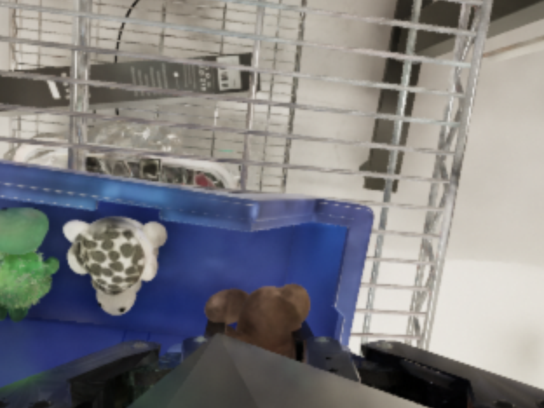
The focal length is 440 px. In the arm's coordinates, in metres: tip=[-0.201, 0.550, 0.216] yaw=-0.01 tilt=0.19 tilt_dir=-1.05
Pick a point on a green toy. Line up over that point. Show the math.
Green toy: pixel (16, 229)
Spot straight below the gripper: (232, 264)
Offset right in the image ≈ -0.127 m
Offset up in the image ≈ 0.034 m
Image right, in the arm's axes = (cos(yaw), sin(yaw)) = (cos(-0.01), sin(-0.01)) = (1.000, -0.010)
Image up, in the arm's axes = (-sin(yaw), cos(yaw)) = (0.010, 1.000)
Move = offset right × image right + offset up × image up = -0.127 × (1.000, -0.010) + 0.034 × (0.010, 1.000) = (-0.127, 0.035) m
Goal = tip + move = (-0.201, 0.550) + (-0.127, 0.035) = (-0.328, 0.585) m
Distance to move = √((-0.127)² + 0.035²) = 0.132 m
Lined up before moving (within 0.02 m)? 0.132 ≥ 0.02, so no
